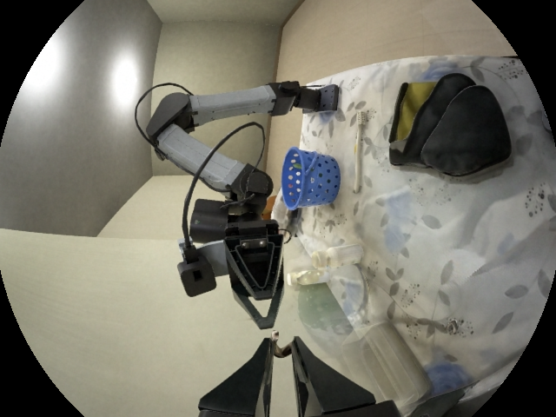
the point at column 317, row 169 to the short white bottle near column 348, row 255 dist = 190 millimetres
distance camera to the clear plastic container near column 391, row 368 = 184 millimetres
lens-to-short white bottle near column 348, row 255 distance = 339 millimetres
lens-to-point at column 230, row 189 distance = 317 millimetres
distance from camera to the blue basket near column 314, row 159 = 403 millimetres
sensor-to-point at column 317, row 169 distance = 410 millimetres
